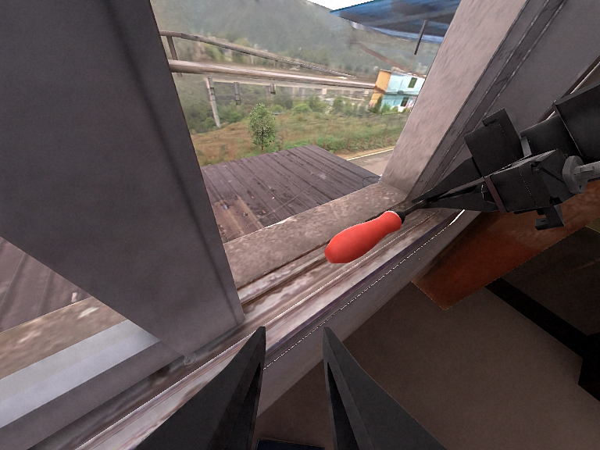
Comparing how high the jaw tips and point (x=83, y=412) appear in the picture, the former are higher.
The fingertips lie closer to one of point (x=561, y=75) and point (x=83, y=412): point (x=83, y=412).
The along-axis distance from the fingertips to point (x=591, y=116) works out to 5 centimeters.
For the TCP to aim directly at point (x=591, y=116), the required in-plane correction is 19 centimeters to the right and 12 centimeters up.
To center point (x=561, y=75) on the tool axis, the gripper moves 26 centimeters to the right and 17 centimeters up.
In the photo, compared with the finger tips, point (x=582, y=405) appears lower.
